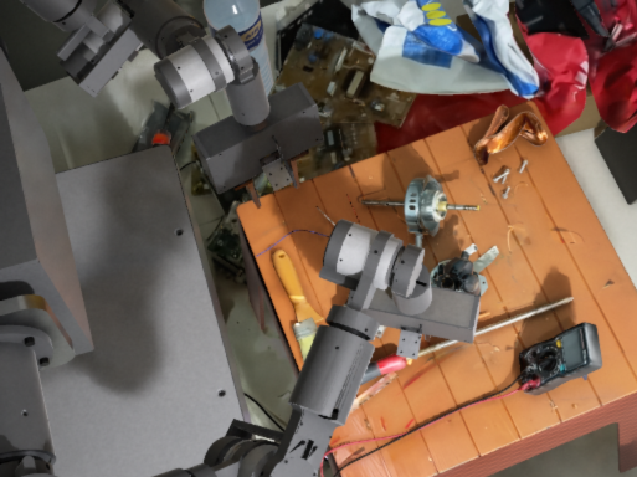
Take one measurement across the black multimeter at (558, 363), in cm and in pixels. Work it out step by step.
Real span ≈ 6.0 cm
Edge pixels: (550, 337), (565, 382)
Span in the image = sqrt((565 - 550)^2 + (382 - 337)^2) = 47 px
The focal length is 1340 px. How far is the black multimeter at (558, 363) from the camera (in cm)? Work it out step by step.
Distance from the camera = focal length * real span / span in the image = 1340 * 6.0 / 47 = 171.1 cm
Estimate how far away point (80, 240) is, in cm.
188.8
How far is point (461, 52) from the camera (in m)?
2.15
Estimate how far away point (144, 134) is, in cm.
233.8
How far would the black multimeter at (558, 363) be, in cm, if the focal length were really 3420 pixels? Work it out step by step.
Distance from the camera = focal length * real span / span in the image = 3420 * 6.0 / 47 = 436.6 cm
